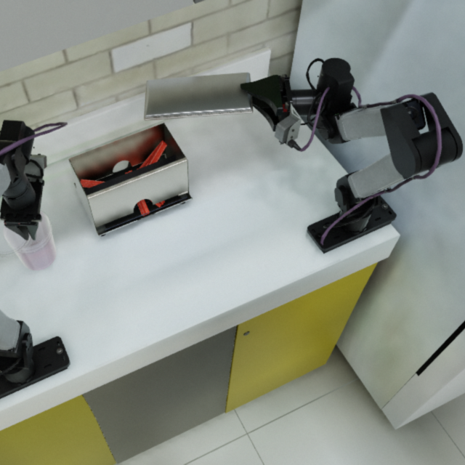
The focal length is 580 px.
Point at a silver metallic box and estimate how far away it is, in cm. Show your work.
Location: (169, 101)
Edge pixels: (145, 99), (247, 93)
Size in pixels = √((247 − 145)² + (99 − 93)²) = 102 px
True size ≈ 22.6 cm
Distance = focal length × true size / size in pixels = 580 × 22.6 / 102 = 128.5 cm
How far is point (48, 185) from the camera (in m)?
1.472
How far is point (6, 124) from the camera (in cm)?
104.5
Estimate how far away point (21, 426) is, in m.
1.301
